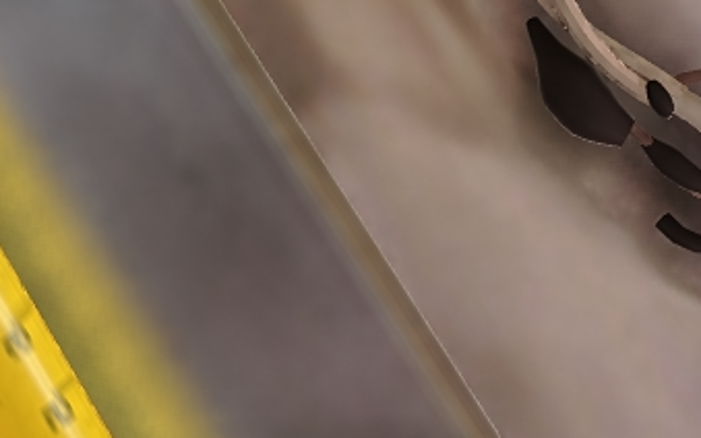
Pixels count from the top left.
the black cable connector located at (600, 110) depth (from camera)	0.189 metres
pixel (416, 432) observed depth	0.132 metres
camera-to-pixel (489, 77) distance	0.206 metres
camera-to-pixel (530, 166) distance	0.204 metres
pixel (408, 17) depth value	0.208 metres
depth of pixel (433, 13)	0.208 metres
